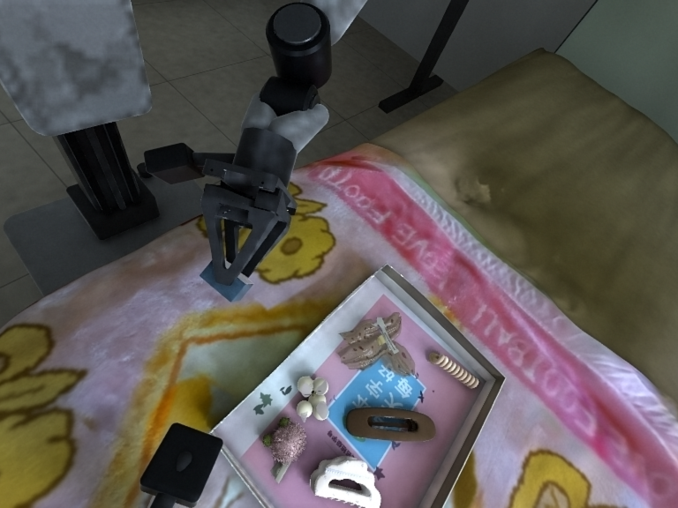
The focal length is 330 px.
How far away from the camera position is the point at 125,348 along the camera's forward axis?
0.37 meters

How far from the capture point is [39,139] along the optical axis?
1157 millimetres

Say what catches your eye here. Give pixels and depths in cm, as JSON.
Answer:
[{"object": "small blue box", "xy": [243, 282], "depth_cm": 30.0}, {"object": "beige coil hair tie", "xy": [445, 362], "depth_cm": 45.6}, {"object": "brown oval hair clip", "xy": [360, 424], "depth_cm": 39.1}, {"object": "pink fluffy hair clip", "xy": [285, 448], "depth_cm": 34.6}]

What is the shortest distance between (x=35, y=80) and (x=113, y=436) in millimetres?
434

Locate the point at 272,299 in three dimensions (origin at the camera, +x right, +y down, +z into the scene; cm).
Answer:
(-9.2, 6.3, 45.0)

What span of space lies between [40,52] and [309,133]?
0.35 metres

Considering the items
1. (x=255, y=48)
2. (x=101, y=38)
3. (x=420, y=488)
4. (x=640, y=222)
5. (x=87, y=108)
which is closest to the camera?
(x=420, y=488)

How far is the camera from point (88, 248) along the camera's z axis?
0.82 meters

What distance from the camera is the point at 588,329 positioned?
588 millimetres

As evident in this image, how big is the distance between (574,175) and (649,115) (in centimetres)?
79.1

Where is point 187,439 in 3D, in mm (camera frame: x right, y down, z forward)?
(-113, 138, 242)

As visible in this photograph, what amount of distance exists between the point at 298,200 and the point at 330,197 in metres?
0.06

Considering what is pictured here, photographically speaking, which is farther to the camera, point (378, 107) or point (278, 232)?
point (378, 107)

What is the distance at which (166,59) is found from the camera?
1.56 m

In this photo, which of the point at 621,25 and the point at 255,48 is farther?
the point at 255,48

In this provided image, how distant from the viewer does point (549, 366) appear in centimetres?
52.2

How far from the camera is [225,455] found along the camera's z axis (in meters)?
0.32

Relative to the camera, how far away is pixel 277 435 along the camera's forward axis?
1.169 feet
